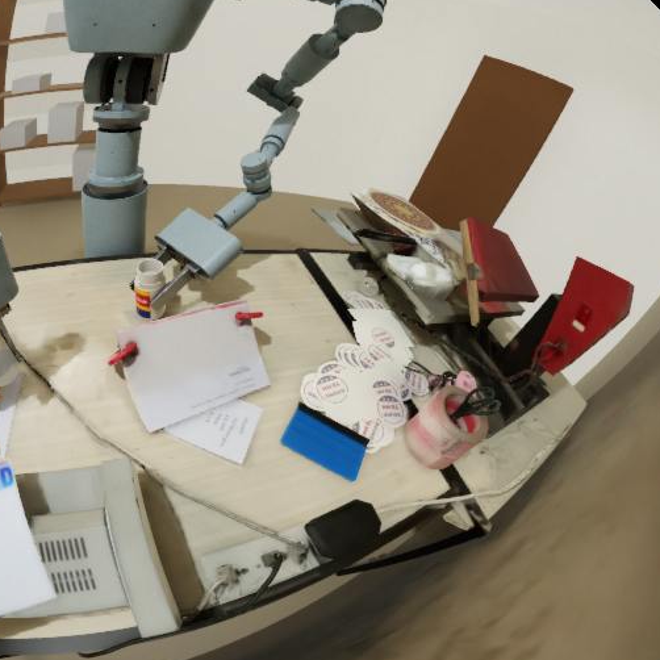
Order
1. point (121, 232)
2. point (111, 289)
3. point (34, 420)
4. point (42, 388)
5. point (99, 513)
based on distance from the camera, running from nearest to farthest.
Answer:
point (99, 513) < point (34, 420) < point (42, 388) < point (111, 289) < point (121, 232)

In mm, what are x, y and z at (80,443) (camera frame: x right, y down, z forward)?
(-342, 153, 339)

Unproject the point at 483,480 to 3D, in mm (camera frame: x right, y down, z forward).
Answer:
(303, 292, 549)

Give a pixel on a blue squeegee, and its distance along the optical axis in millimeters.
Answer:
(313, 439), 488 millimeters

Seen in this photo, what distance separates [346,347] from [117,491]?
1.595 feet

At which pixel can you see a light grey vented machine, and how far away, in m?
(65, 510), 0.231 m

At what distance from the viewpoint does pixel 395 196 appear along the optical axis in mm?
972

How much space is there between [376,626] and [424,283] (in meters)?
0.684

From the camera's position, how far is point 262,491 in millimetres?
406

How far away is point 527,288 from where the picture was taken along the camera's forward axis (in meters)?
0.650

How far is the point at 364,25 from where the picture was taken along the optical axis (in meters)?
0.411

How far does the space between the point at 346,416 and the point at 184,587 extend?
36.6cm

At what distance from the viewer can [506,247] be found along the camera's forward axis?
0.620 metres

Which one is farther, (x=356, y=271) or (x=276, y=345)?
(x=356, y=271)

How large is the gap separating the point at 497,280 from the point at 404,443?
13.77 inches

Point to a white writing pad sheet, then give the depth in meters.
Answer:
(19, 560), 0.143 meters

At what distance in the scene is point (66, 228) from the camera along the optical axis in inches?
63.60

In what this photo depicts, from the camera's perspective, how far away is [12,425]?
0.979 ft

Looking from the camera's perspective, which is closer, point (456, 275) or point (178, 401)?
point (178, 401)

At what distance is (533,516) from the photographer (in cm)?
46.5
